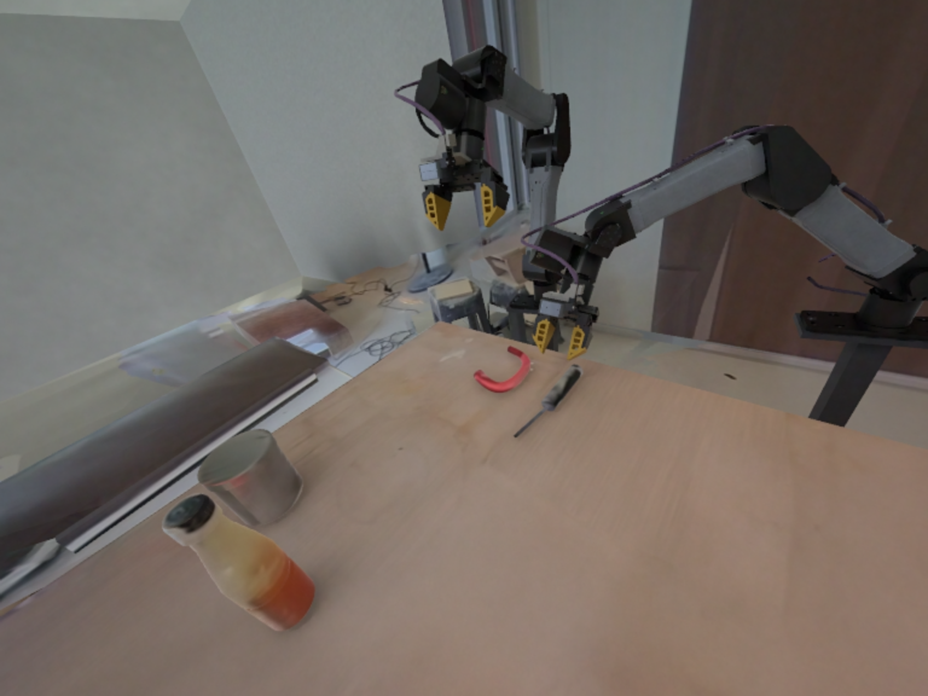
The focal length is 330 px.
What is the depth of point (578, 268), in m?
0.586
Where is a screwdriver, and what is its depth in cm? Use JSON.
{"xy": [549, 404], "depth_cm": 57.6}
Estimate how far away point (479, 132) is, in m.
0.551
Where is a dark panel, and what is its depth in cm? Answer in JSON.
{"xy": [85, 479], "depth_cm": 65.5}
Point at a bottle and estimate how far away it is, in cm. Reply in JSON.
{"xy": [257, 564], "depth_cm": 32.7}
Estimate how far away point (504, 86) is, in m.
0.565
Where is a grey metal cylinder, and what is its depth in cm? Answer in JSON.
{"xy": [256, 493], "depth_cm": 46.9}
